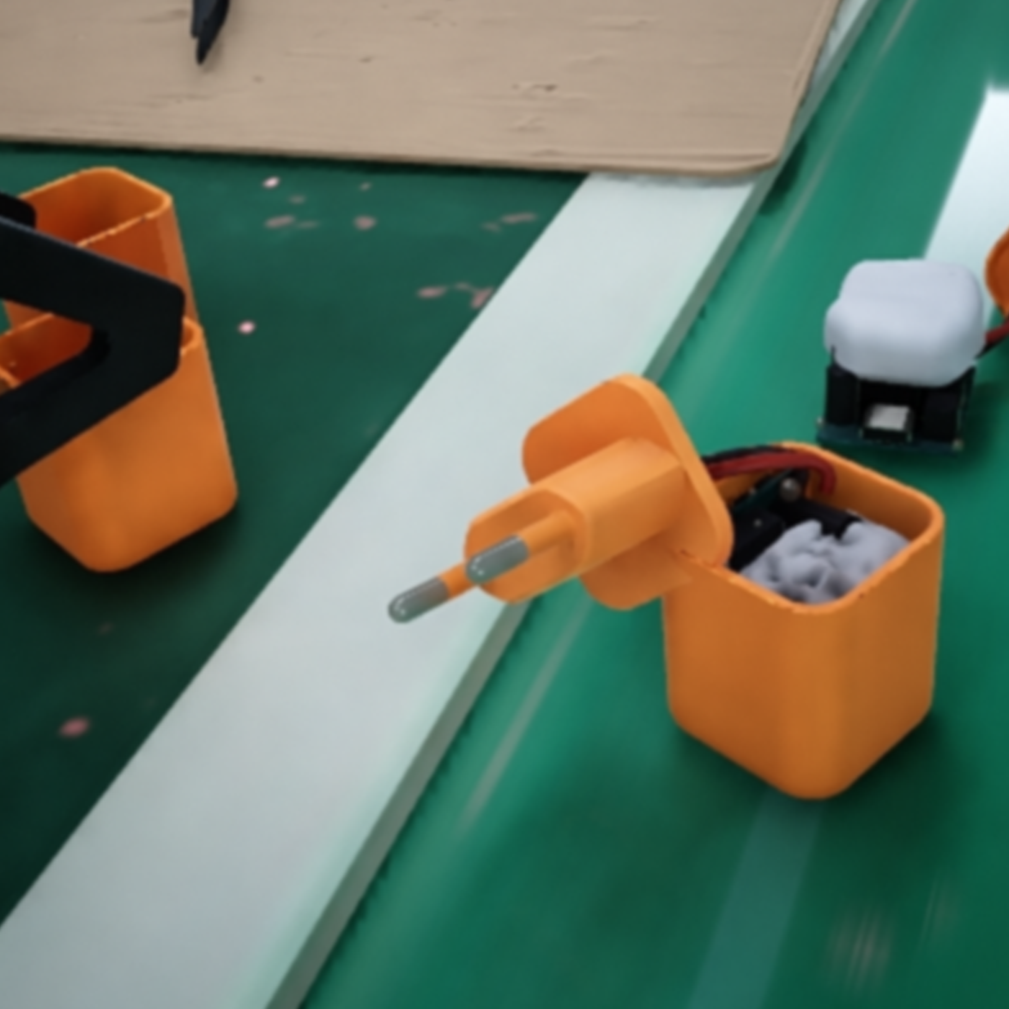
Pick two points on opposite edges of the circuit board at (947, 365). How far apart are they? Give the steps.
Real size: about 3.5 cm
Endpoints: (939, 454), (958, 265)
Apparent size = sqrt((958 - 939)^2 + (454 - 265)^2) = 190 px
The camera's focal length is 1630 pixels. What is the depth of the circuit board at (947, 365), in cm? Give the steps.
Distance from the camera = focal length * real size / apparent size = 1630 * 3.5 / 190 = 30.0 cm
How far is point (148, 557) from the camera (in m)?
0.284
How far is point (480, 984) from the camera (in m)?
0.209
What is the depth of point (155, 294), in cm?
24.7
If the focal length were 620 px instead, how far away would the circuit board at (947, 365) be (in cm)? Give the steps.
Distance from the camera = focal length * real size / apparent size = 620 * 3.5 / 190 = 11.4 cm
